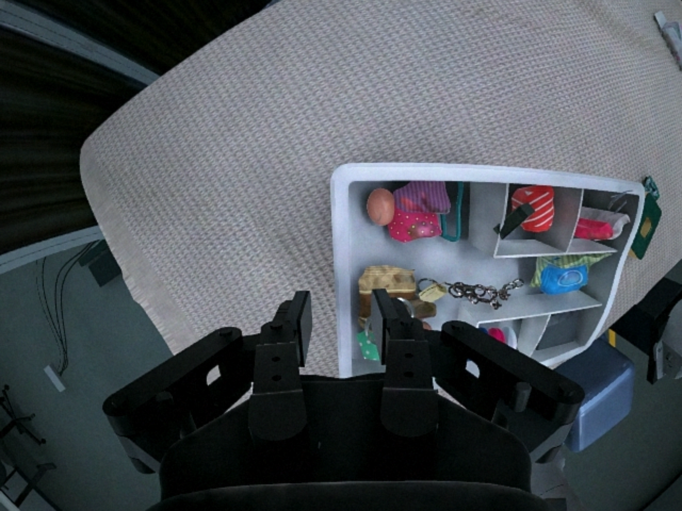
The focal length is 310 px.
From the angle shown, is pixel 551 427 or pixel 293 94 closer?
pixel 551 427

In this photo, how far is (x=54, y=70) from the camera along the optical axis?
0.340m

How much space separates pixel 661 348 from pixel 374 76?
833 millimetres

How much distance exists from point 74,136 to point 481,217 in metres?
0.764

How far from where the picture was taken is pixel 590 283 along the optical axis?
19.6cm

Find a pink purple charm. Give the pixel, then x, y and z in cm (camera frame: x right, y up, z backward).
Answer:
(412, 204), at (4.1, 2.9, -17.6)

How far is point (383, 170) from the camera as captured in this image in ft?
0.445

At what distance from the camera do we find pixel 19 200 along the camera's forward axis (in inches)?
14.33

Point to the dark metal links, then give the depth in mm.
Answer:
(464, 287), 165 mm

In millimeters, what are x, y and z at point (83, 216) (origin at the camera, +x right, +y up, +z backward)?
(-630, 95, -582)

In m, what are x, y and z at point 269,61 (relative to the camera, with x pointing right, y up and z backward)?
(-0.091, 0.245, -0.336)

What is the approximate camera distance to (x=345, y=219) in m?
0.144

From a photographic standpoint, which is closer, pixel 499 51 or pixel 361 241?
pixel 361 241

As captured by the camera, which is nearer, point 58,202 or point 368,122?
point 368,122

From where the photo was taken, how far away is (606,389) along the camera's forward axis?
1.492 feet

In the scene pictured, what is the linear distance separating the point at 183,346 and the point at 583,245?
51.4cm

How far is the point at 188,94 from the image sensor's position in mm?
344

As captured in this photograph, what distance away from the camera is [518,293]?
212 mm

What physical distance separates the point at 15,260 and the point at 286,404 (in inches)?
27.24
